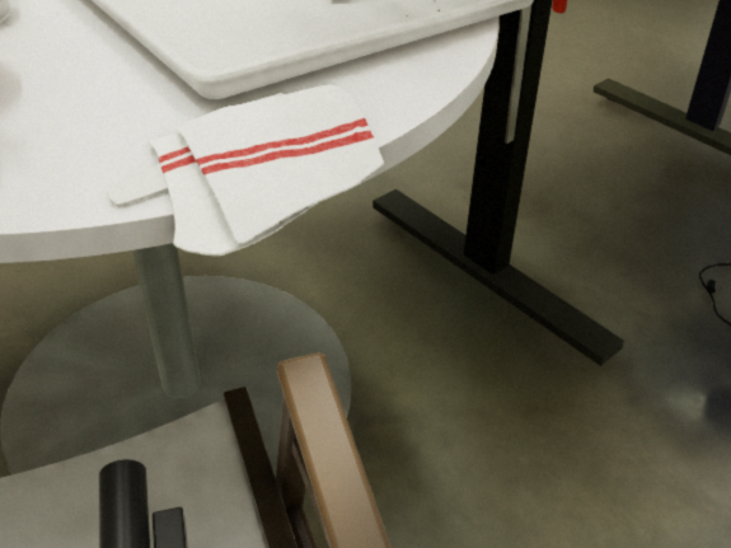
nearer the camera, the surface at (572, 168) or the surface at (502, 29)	the surface at (502, 29)
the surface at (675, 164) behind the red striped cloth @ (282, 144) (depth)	4.4 feet
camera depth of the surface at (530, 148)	6.7 feet
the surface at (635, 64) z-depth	7.9 feet
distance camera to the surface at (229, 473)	2.6 feet
